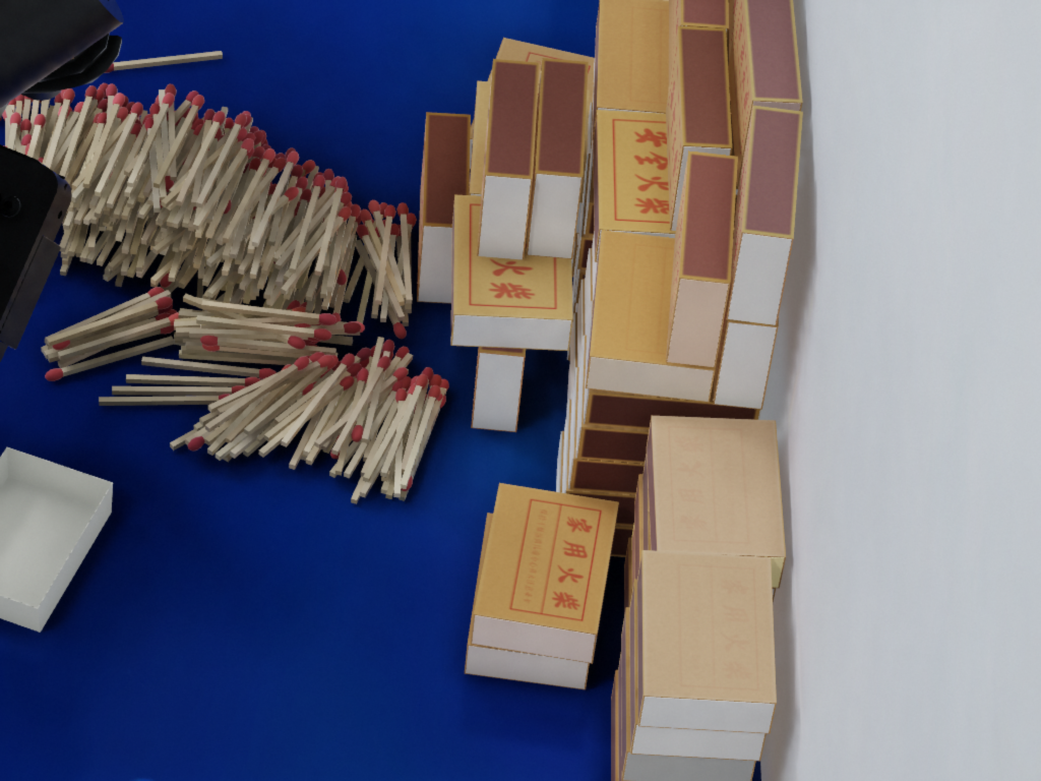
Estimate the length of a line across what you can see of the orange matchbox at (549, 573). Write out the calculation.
Actual size ~ 3.6 cm
Endpoints: (484, 562), (605, 583)
Size in pixels = sqrt((605 - 484)**2 + (583 - 562)**2) = 123 px
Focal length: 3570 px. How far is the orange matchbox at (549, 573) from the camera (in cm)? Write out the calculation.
Distance = focal length * actual size / size in pixels = 3570 * 3.6 / 123 = 104.5 cm
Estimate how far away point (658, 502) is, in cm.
99.8
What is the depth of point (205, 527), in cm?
107.2
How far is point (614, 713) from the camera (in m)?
1.025
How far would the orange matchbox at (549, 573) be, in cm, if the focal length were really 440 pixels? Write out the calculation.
Distance = focal length * actual size / size in pixels = 440 * 3.6 / 123 = 12.9 cm
